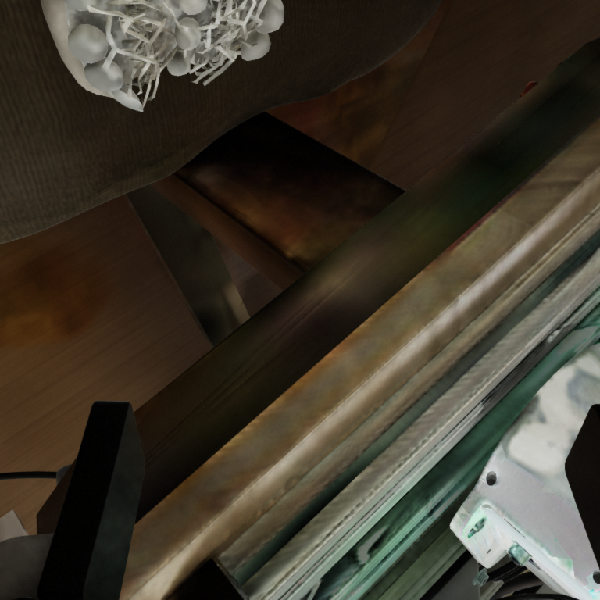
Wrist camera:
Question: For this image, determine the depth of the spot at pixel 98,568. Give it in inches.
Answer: 4.2 in

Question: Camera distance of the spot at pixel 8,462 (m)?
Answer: 1.239 m

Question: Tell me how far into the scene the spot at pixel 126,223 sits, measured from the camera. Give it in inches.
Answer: 44.7 in

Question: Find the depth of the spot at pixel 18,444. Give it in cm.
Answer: 123.2 cm

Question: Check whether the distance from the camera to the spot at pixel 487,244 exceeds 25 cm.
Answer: yes

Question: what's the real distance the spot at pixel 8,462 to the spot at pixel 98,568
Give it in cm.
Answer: 126.3 cm

